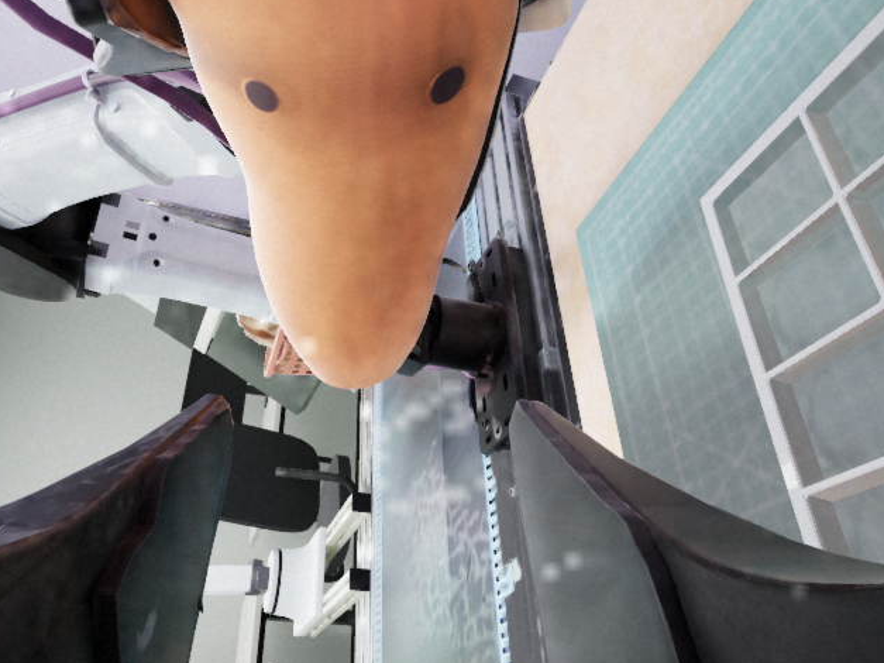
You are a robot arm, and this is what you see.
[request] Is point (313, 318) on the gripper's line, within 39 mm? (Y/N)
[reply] Y
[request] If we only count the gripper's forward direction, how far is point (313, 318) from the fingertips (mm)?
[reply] 10 mm
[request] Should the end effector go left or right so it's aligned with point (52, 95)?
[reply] Left
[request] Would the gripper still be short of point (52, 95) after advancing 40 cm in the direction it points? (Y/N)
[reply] N
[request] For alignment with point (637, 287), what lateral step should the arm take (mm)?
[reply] 170 mm right
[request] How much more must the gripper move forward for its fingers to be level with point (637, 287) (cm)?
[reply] 21.4 cm
